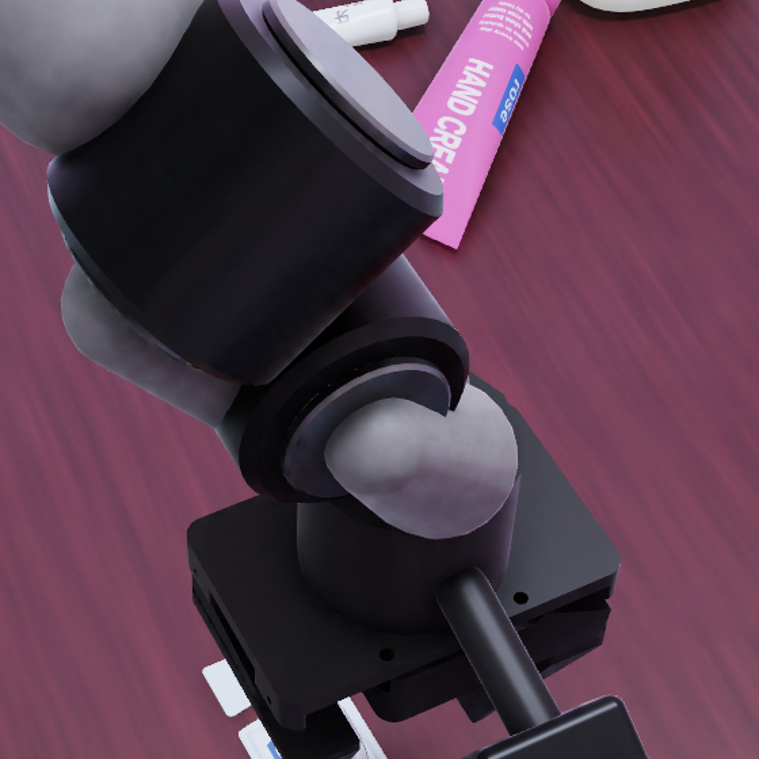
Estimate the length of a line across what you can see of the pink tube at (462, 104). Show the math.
Actual size ≈ 3.7 cm
Edge pixels: (426, 90), (507, 123)
Size in pixels = sqrt((507 - 426)^2 + (123 - 90)^2) = 87 px
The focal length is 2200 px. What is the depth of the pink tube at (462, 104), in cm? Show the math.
Depth = focal length * actual size / size in pixels = 2200 * 3.7 / 87 = 93.6 cm
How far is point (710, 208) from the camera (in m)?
0.892
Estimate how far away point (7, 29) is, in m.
0.422
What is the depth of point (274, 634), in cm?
57.3
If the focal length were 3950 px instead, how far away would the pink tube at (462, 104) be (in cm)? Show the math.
Depth = focal length * actual size / size in pixels = 3950 * 3.7 / 87 = 168.0 cm
